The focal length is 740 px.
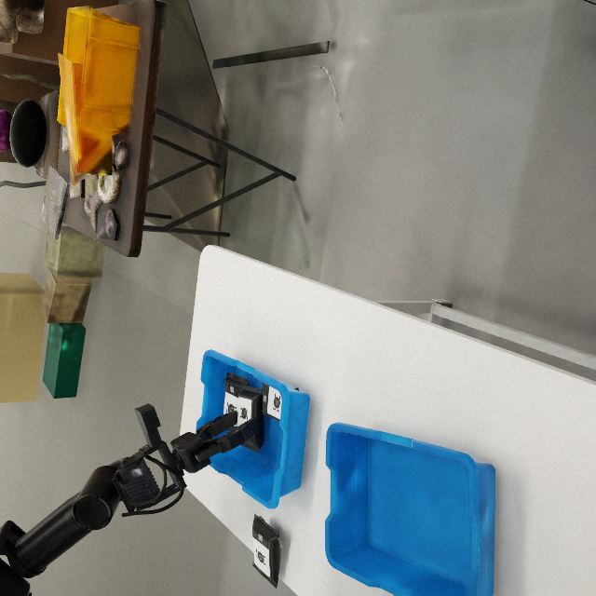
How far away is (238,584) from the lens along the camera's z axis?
10.011 ft

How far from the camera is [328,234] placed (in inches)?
101.40

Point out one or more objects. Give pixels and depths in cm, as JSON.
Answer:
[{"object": "orange bin", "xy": [107, 111], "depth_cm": 209.4}, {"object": "grey rectangular slab", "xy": [55, 190], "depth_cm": 265.5}, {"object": "black packet", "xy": [264, 548], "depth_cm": 145.3}, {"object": "blue bin", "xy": [439, 544], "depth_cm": 113.0}]

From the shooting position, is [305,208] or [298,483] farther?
[305,208]

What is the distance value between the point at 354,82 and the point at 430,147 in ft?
1.460

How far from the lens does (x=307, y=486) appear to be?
1.409m

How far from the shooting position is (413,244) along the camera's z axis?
2.237 metres

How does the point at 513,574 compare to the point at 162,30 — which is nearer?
the point at 513,574

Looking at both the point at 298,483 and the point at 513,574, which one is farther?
the point at 298,483

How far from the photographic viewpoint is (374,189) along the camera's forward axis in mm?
2379

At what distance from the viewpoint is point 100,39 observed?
2.019 meters

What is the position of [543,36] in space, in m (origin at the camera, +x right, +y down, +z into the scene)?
(0.617, -0.657, 1.864)

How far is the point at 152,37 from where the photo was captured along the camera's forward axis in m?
2.025

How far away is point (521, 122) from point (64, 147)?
1.536m

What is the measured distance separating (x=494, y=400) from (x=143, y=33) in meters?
1.525

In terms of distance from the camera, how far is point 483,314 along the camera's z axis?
201.5cm

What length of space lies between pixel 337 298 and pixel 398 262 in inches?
38.87

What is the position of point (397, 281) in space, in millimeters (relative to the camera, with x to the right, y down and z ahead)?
(307, -50, 2293)
